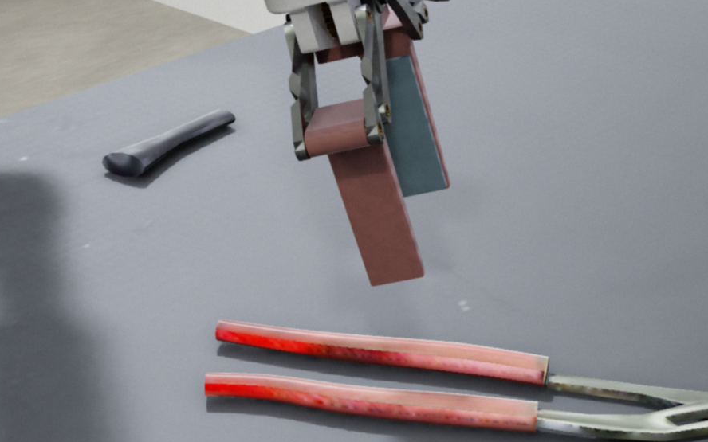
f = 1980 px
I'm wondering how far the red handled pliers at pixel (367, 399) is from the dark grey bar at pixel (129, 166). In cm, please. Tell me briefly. Just about 25.6 cm.
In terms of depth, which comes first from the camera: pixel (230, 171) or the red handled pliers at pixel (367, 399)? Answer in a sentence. The red handled pliers at pixel (367, 399) sit closer.
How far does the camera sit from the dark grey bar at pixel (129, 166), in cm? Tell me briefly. Maybe 99.1 cm.
